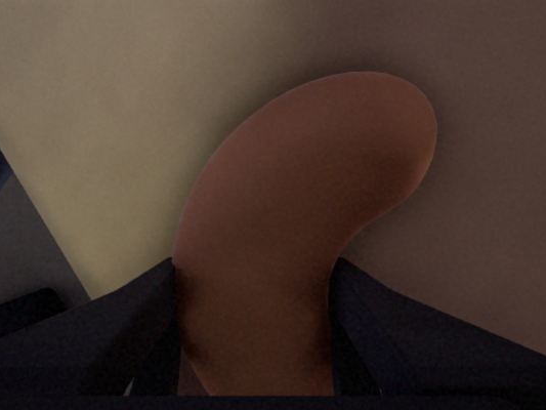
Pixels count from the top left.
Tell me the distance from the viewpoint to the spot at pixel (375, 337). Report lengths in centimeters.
approx. 11.4 cm
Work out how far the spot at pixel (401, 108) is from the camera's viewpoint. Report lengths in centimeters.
approx. 13.6 cm
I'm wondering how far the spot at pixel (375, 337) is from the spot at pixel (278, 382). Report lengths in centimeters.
approx. 5.2 cm
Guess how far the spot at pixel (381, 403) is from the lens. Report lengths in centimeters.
approx. 8.7 cm
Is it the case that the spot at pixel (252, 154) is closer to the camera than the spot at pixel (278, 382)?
yes
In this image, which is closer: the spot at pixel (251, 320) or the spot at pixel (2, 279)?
the spot at pixel (251, 320)
